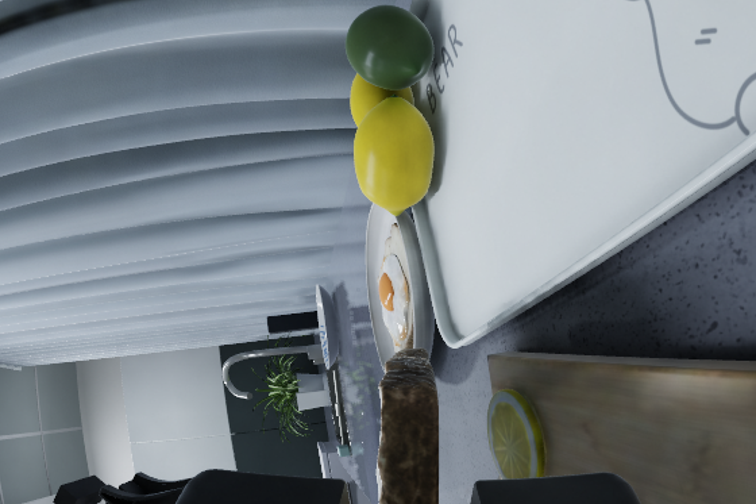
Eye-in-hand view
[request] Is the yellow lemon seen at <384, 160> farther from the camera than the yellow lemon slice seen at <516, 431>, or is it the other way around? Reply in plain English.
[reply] The yellow lemon sits farther back.
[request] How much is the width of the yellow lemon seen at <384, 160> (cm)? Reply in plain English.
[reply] Approximately 7.2 cm.
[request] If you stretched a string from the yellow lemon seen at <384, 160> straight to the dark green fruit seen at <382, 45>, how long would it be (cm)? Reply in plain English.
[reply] I get 8.4 cm.
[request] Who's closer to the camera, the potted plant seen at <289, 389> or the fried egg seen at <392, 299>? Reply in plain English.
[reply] Going with the fried egg.
